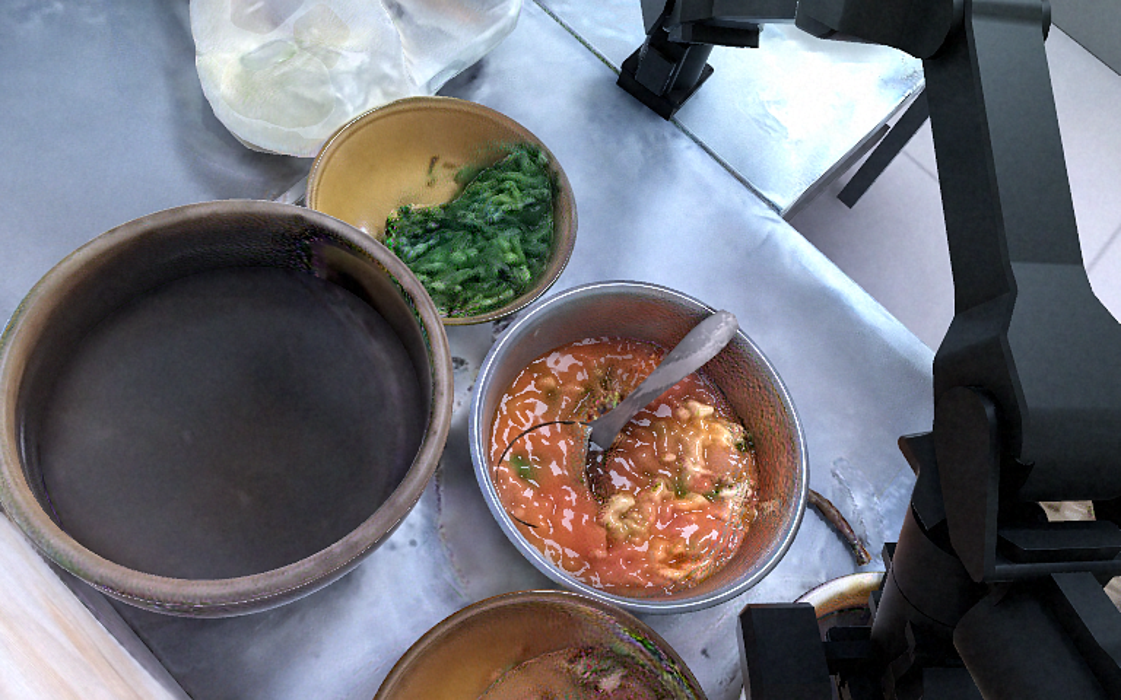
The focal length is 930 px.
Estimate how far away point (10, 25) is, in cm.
72.5
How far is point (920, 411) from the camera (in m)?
0.75
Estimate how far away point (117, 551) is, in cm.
49.3
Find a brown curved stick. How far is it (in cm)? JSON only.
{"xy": [819, 500], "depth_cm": 68.4}
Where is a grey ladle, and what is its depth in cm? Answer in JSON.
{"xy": [717, 328], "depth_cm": 65.2}
